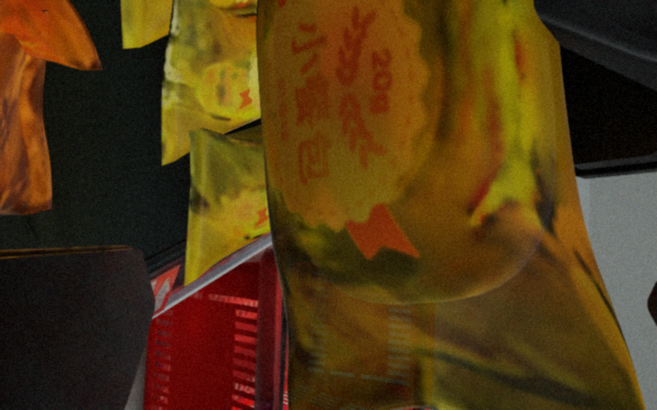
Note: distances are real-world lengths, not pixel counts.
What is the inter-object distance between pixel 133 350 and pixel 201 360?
718 mm

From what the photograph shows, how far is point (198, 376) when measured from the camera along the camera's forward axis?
2.512 ft

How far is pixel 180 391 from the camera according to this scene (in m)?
0.785

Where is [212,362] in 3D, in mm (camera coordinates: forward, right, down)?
(750, -143, 195)

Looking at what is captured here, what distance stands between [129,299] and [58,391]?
0.78 inches

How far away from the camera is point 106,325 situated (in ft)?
0.230

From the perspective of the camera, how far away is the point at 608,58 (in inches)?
3.88

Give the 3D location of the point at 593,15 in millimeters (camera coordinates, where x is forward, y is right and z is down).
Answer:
(93, 41, -29)

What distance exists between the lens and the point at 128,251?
0.255ft

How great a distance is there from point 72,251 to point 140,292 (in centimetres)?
2.1

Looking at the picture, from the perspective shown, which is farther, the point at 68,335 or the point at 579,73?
the point at 579,73

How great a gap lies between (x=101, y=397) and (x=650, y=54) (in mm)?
94

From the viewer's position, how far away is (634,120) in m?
0.153

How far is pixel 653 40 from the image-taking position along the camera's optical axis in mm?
98

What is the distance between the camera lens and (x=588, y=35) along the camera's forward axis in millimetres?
93

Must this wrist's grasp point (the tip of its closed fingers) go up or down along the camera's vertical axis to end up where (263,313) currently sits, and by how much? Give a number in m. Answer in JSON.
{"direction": "down", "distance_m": 0.110}

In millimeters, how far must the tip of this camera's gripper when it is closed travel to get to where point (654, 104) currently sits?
99

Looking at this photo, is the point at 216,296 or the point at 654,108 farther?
the point at 216,296

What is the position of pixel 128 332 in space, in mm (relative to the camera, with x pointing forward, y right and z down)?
(78, -25, 16)

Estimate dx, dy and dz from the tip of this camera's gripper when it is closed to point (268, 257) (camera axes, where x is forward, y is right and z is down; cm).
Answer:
(58.6, -7.8, 4.8)

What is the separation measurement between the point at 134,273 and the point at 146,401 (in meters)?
0.824

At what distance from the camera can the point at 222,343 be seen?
74.0 cm

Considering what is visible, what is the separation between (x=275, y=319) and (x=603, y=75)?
0.539 metres

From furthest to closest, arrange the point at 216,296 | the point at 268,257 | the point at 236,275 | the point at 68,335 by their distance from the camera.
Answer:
the point at 216,296 > the point at 236,275 > the point at 268,257 > the point at 68,335

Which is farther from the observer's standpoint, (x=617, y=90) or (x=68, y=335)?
(x=617, y=90)

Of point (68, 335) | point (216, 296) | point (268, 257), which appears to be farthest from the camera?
point (216, 296)

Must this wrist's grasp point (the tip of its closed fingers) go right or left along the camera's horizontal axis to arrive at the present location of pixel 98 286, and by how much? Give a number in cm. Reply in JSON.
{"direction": "left", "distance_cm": 3.6}
